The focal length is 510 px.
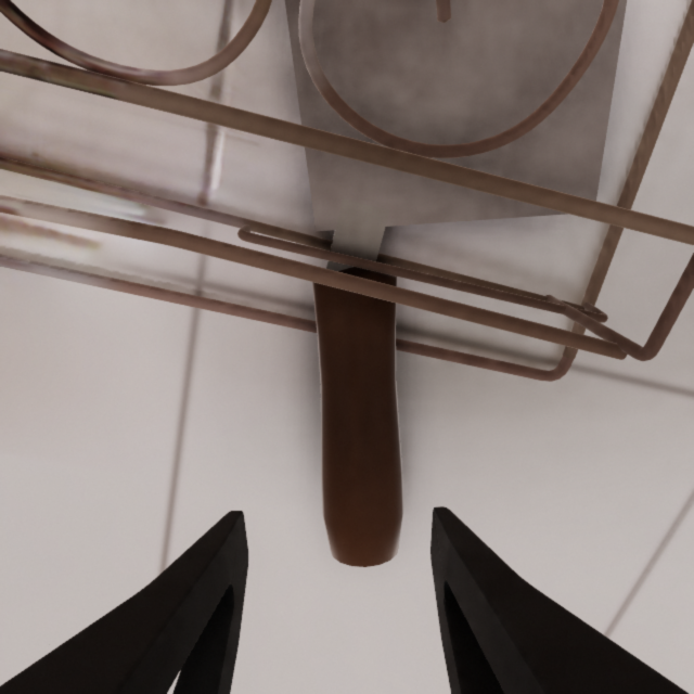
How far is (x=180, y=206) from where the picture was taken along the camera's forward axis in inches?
6.03

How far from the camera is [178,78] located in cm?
9.4

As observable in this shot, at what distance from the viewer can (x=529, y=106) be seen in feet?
0.447

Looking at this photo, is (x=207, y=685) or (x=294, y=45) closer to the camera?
(x=207, y=685)

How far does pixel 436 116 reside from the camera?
0.137m

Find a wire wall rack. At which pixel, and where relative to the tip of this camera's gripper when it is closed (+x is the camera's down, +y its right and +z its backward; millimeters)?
(613,346), offset (-41, 68, -13)

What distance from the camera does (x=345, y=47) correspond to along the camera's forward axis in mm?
130

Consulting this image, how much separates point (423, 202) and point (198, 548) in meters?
0.107

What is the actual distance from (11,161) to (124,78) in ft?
0.255

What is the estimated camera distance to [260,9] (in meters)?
0.090

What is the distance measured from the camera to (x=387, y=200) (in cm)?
14.6

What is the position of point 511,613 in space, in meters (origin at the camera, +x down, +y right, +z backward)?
(0.035, 0.022, -0.068)

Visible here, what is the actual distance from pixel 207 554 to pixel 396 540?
0.372ft

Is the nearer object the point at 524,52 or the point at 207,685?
the point at 207,685

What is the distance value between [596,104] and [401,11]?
57 mm

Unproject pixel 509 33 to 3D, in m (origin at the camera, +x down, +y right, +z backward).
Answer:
(-0.079, 0.041, -0.129)

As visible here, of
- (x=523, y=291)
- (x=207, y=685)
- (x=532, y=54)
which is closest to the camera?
(x=207, y=685)

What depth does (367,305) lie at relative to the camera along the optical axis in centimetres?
14.9
